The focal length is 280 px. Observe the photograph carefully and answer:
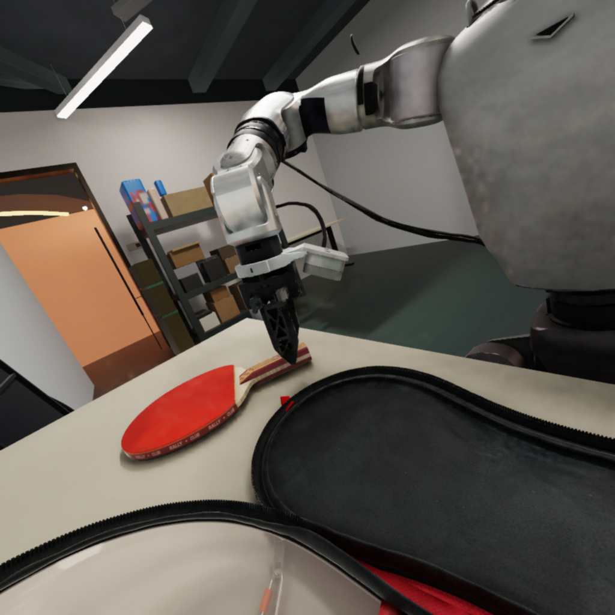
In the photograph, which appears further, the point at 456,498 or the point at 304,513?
the point at 304,513

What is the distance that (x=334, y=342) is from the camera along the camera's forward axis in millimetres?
429

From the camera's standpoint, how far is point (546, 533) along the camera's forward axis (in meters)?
0.142

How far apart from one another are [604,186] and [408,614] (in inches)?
13.53

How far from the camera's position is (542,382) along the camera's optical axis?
23.1cm

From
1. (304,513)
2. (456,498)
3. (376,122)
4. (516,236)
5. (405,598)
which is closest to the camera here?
(405,598)

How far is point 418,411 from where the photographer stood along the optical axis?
24.5 cm

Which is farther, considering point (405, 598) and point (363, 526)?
point (363, 526)

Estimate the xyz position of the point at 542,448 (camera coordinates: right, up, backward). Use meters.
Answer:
(0.150, -0.090, -0.180)

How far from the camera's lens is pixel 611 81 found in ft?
0.684

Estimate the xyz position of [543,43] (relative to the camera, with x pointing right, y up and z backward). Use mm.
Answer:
(187, 209, -224)

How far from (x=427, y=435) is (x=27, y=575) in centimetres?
24.5

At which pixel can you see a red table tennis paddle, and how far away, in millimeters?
(166,435), 317 millimeters

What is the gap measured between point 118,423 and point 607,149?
24.90 inches

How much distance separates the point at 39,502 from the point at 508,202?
0.600 metres

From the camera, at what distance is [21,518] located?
291 millimetres

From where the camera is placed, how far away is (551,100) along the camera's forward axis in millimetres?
233

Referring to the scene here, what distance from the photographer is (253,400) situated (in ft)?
1.162
